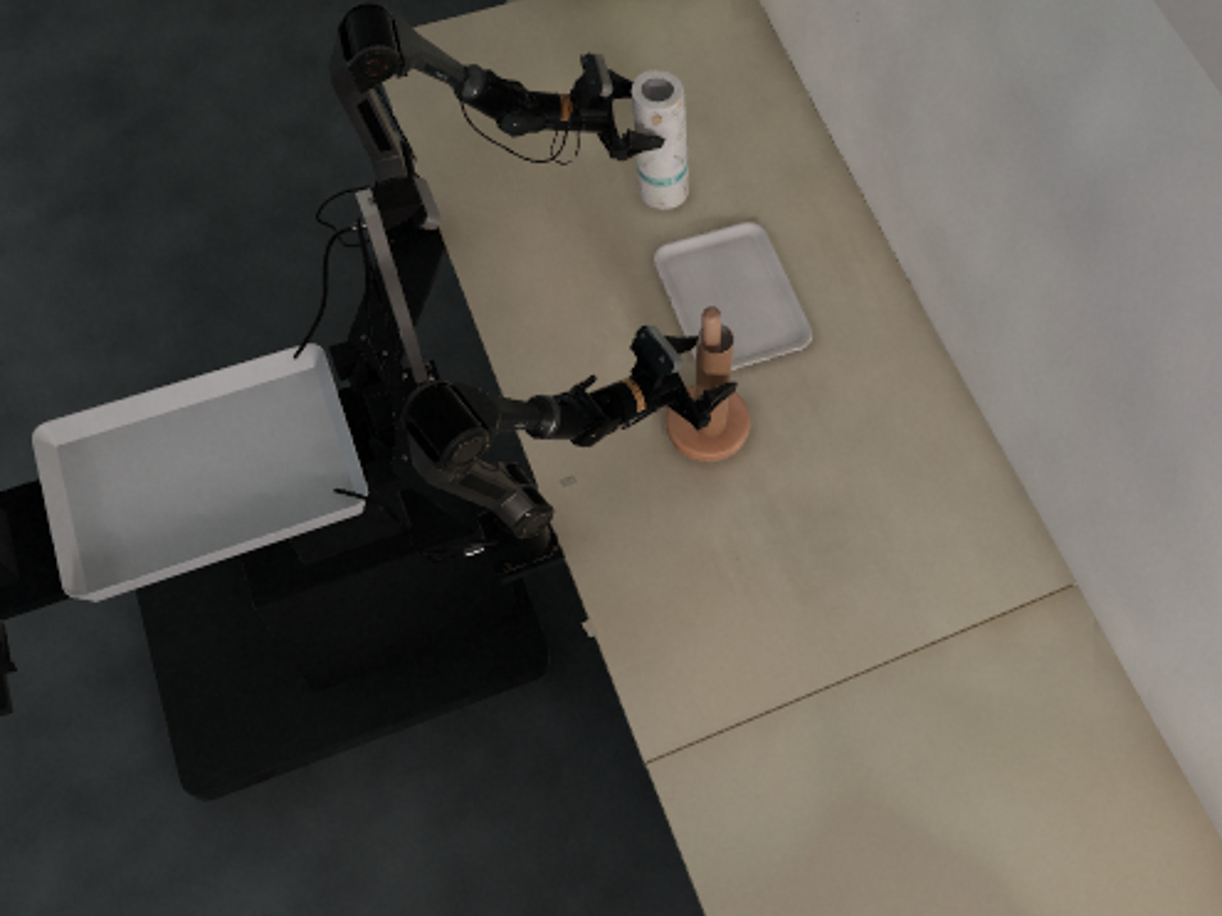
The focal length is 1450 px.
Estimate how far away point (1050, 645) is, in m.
2.107
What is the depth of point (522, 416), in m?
1.796
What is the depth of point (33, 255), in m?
3.198
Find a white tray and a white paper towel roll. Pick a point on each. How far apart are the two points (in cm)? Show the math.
White tray: at (766, 332), depth ≈ 233.2 cm
White paper towel roll: at (665, 193), depth ≈ 240.4 cm
Gap in the image plane ≈ 28.8 cm
Depth gap = 240.4 − 233.2 = 7.2 cm
Straight-line distance = √(gap in the image plane² + depth gap²) = √(28.8² + 7.2²) = 29.7 cm
